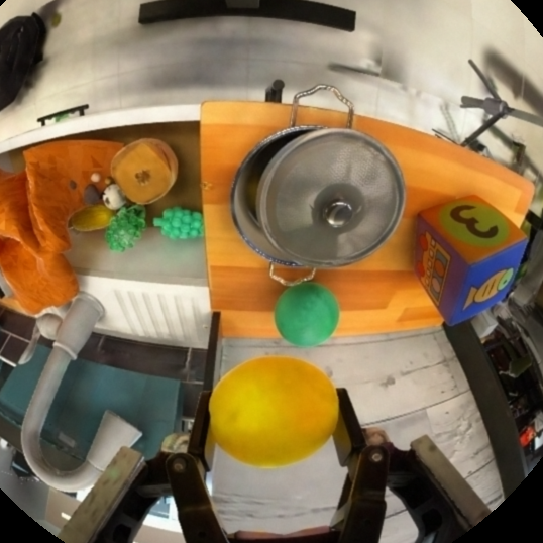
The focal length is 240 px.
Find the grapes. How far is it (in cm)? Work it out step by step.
Pixel: (185, 222)
Edge pixels: (178, 206), (178, 238)
Apparent span = 238 - 206 = 32 px
True span ≈ 3.8 cm
Distance = focal length · true span / apparent span = 240 · 3.8 / 32 = 28.5 cm
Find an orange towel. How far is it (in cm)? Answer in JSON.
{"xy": [33, 198], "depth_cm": 14.8}
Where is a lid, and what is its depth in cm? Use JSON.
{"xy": [334, 170], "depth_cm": 13.1}
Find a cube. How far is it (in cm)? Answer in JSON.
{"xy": [451, 243], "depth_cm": 14.0}
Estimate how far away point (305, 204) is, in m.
0.144
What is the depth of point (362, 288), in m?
0.236
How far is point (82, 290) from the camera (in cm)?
23.7
